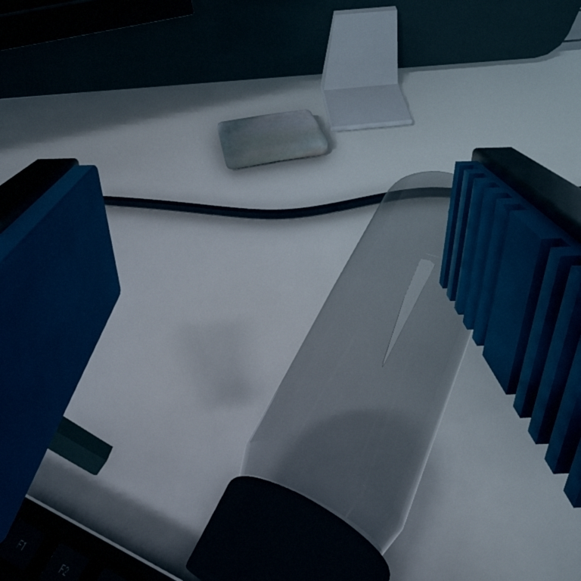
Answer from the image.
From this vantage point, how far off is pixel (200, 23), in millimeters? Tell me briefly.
About 341 millimetres.
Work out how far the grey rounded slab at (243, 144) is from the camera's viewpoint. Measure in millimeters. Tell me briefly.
Roughly 333 millimetres.
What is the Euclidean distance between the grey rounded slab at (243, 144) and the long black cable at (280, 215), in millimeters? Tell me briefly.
Roughly 57 millimetres in a straight line.
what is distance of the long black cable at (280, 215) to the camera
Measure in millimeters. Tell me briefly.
Looks like 311 millimetres.
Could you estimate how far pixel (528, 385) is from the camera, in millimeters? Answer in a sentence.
I'd estimate 58 millimetres.
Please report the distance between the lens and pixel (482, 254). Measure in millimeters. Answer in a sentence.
I'd estimate 70 millimetres.
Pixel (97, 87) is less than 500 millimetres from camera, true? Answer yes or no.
yes
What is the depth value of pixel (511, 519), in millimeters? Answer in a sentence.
The depth is 221 millimetres.
